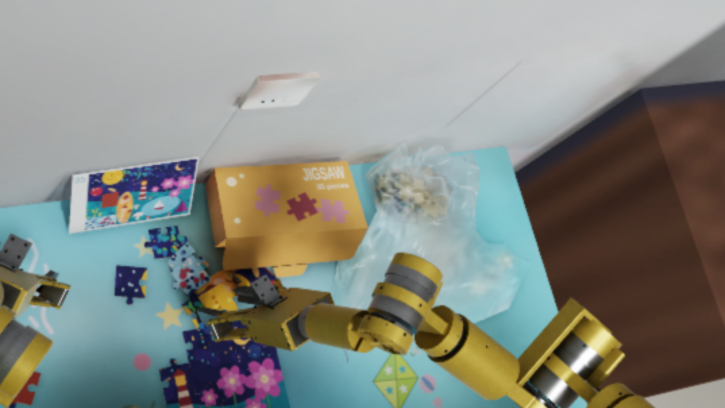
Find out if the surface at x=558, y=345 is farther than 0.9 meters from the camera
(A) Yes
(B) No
A
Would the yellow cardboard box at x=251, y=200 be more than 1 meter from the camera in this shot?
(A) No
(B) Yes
B
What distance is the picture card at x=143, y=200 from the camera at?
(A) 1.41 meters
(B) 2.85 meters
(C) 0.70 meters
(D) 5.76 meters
A
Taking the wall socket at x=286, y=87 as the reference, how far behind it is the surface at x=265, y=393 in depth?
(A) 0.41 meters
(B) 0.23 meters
B
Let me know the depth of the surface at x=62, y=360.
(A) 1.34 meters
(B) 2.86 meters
A
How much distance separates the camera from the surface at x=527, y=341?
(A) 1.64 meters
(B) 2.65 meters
A
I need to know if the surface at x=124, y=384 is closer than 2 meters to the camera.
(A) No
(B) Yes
B
